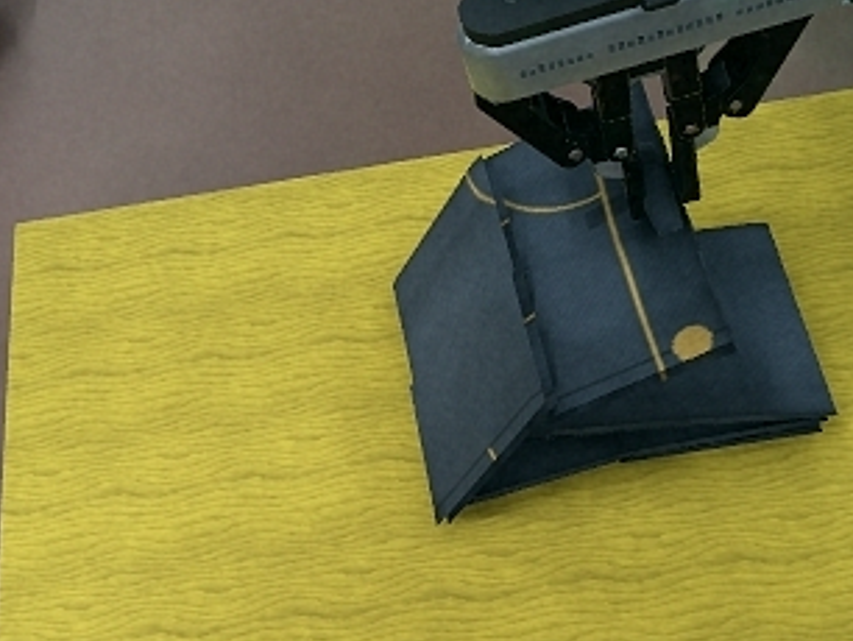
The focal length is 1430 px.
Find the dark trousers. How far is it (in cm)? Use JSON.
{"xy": [544, 257], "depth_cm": 63.8}
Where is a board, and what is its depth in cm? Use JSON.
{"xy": [631, 606], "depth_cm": 61.4}
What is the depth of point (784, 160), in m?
0.762
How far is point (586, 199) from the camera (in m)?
0.639
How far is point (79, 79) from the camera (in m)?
1.035
